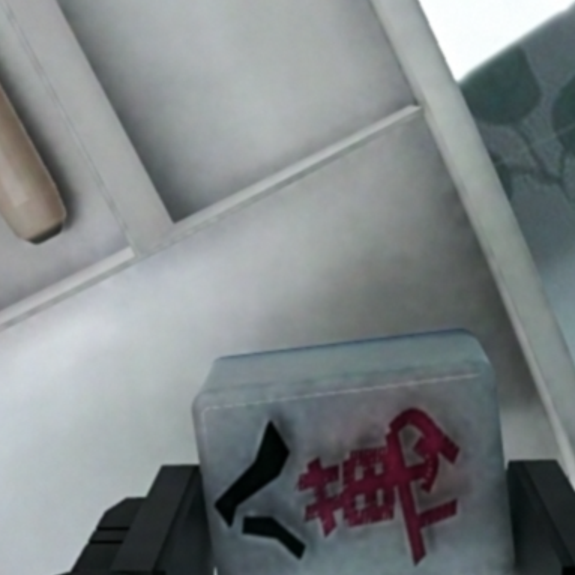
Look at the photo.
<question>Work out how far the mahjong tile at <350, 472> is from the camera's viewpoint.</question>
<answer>14.4cm</answer>
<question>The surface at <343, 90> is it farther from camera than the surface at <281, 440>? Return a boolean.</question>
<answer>true</answer>
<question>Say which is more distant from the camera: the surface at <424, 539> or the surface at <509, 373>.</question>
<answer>the surface at <509, 373></answer>
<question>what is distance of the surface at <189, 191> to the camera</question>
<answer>19.1cm</answer>
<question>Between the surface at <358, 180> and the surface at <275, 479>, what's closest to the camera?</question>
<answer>the surface at <275, 479></answer>
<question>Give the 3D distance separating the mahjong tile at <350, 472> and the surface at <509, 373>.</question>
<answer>6.2cm</answer>
